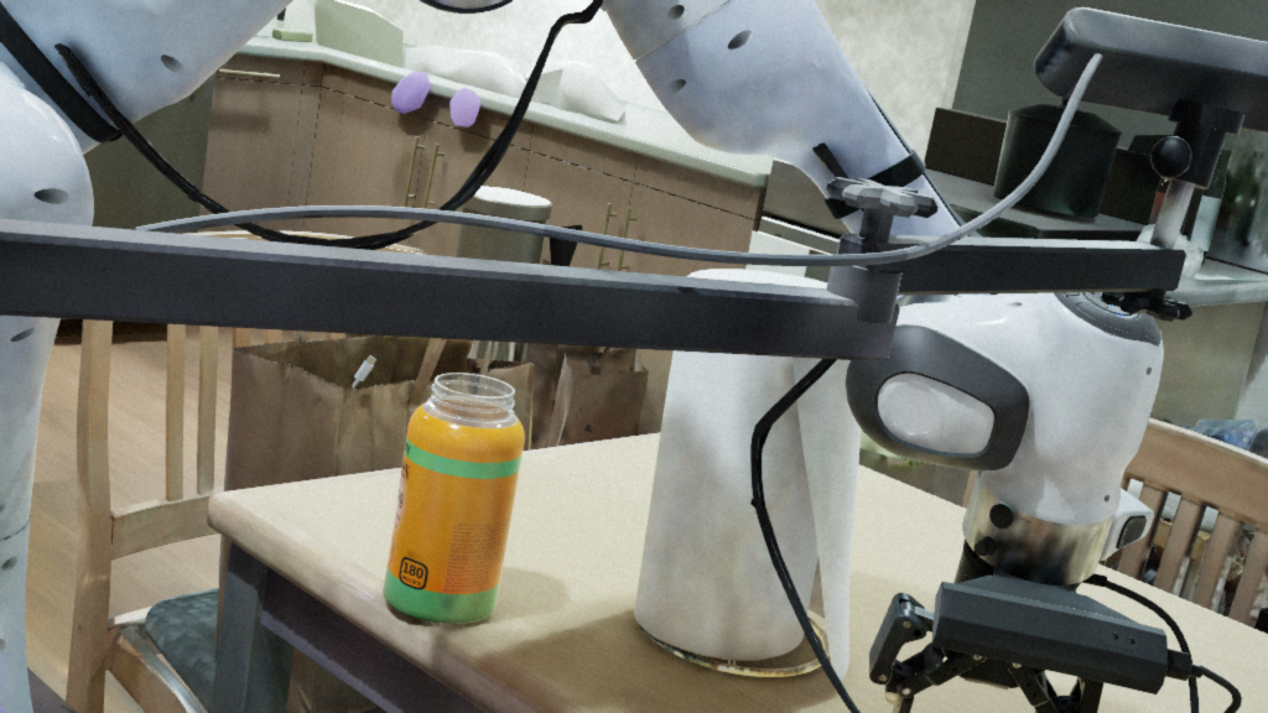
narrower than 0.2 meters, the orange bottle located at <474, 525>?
Yes.
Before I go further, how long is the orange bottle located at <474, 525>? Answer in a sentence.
It measures roughly 0.19 meters.
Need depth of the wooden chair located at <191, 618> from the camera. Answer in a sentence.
The camera is 1.79 meters from the wooden chair located at <191, 618>.
